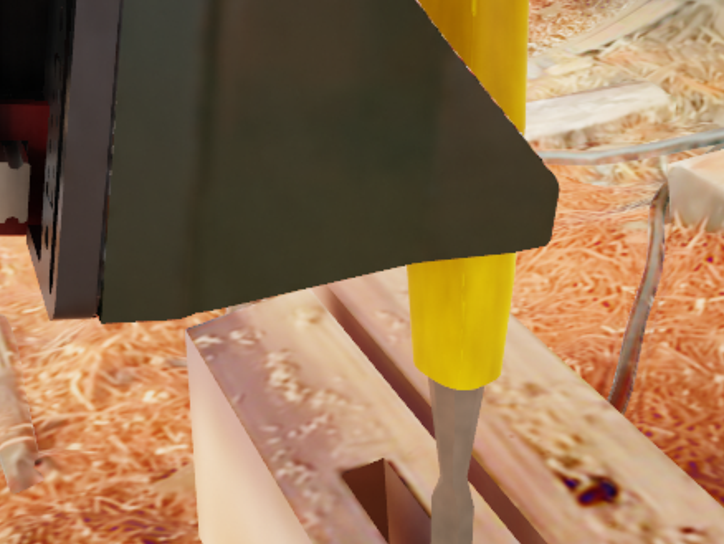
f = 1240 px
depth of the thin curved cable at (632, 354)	77.7 centimetres
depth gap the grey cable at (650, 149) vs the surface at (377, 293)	55.5 centimetres
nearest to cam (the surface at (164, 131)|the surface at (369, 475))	The surface at (164, 131)
